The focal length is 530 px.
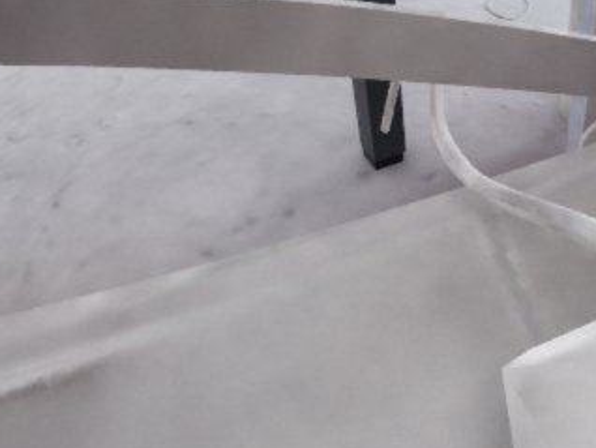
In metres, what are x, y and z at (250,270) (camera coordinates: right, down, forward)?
(-0.013, 0.013, 0.145)

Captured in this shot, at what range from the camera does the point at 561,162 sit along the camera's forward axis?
0.149 meters

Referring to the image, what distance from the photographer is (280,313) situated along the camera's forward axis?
0.133 m

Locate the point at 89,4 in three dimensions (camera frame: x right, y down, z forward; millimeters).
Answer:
(-52, -47, 112)

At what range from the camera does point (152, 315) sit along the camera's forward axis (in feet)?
0.457

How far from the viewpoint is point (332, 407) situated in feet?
0.367

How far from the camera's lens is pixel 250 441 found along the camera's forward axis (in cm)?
11.0

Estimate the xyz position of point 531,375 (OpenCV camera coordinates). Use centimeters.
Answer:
(2.9, 2.1, 6.3)

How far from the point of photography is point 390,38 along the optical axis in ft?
0.418

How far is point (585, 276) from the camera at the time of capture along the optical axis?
118mm

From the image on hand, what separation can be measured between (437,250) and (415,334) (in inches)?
1.06

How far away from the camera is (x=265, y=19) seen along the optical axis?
0.120m

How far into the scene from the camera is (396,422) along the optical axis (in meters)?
0.106
